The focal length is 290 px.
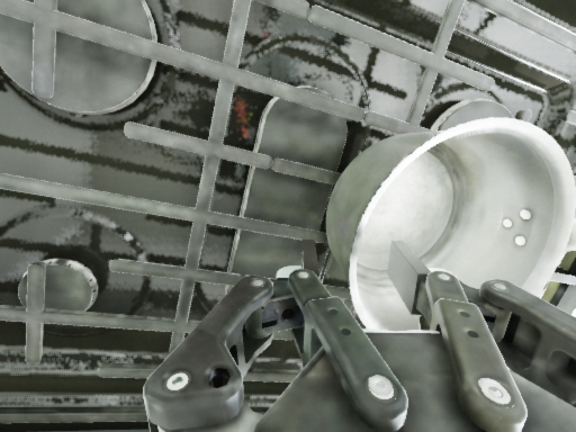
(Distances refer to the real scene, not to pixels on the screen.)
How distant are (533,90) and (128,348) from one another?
51.5 cm

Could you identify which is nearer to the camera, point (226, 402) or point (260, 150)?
point (226, 402)

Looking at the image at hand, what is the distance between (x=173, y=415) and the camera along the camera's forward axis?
0.067m

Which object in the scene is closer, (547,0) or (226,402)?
(226,402)

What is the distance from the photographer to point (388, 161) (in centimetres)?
17.0

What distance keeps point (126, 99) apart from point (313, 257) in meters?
0.185

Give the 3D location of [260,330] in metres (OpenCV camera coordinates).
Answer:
(-0.011, 0.045, 0.114)

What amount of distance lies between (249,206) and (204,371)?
18.9cm

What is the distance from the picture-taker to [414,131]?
0.764 ft

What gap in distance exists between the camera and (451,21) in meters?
0.212

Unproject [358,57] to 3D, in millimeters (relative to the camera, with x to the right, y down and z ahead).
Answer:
(64, -144, 265)

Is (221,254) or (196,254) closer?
(196,254)

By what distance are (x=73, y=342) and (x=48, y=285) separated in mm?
87

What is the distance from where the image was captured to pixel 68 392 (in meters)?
0.288

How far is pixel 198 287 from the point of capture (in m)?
0.300

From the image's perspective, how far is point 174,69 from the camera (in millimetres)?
236

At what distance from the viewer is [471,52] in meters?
0.279
